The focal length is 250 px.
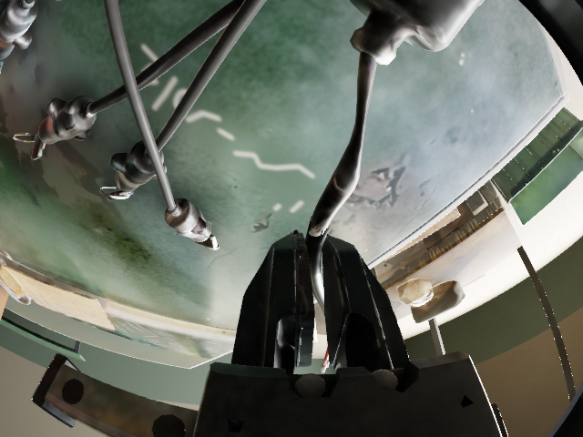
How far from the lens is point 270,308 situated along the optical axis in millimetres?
55

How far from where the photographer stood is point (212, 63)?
0.273 feet

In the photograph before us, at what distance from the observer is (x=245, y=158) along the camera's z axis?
172 mm

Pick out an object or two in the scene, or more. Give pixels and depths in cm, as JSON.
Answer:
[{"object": "beige cardboard sheet", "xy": [92, 312], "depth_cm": 35.9}, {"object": "cream bag", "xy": [414, 293], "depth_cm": 150.9}]

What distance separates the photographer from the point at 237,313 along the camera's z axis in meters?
0.398

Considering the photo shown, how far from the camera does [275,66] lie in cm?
12.4

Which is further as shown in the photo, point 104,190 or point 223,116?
point 104,190

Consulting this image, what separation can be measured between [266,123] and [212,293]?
0.264 m

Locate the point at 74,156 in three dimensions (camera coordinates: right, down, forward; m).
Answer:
(-0.176, -0.051, 0.147)

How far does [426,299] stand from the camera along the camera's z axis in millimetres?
1556

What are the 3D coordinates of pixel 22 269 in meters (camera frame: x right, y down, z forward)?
(-0.515, 0.098, 0.279)

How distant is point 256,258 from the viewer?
0.268m

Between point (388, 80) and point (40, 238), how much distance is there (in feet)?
1.382

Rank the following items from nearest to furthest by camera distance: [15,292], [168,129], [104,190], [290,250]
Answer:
[290,250] → [168,129] → [104,190] → [15,292]

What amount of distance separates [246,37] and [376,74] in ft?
0.256

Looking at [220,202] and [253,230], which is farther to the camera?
[253,230]

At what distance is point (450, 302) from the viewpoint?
1.563m

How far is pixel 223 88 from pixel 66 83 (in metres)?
0.116
